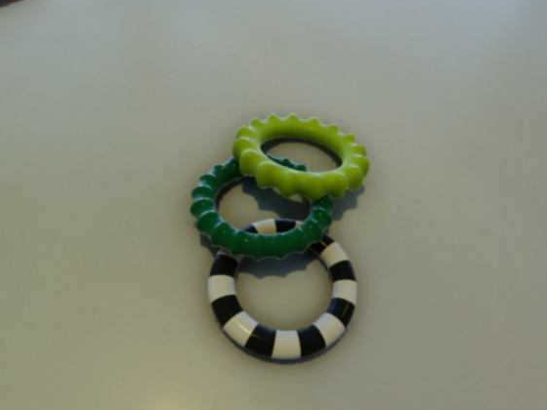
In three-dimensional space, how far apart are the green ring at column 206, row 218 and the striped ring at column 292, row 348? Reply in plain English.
Measured in 3D, the distance from the green ring at column 206, row 218 to the striped ring at column 292, row 348 is 2.4 inches.
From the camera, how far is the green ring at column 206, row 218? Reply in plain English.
Along the camera's viewing axis, the green ring at column 206, row 218 is 6.5 inches out.
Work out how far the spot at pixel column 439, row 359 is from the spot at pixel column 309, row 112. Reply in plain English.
A straight line from the spot at pixel column 439, row 359 to the spot at pixel column 309, row 112 would be 5.9 inches long.
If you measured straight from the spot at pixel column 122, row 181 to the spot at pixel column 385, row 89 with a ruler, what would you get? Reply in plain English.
A string stretched from the spot at pixel column 122, row 181 to the spot at pixel column 385, row 89 would measure 6.8 inches.
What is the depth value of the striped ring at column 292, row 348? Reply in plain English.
The picture puts the striped ring at column 292, row 348 at a depth of 5.8 inches.
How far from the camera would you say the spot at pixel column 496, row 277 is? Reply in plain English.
In this image, the depth of the spot at pixel column 496, row 277 is roughly 7.2 inches.
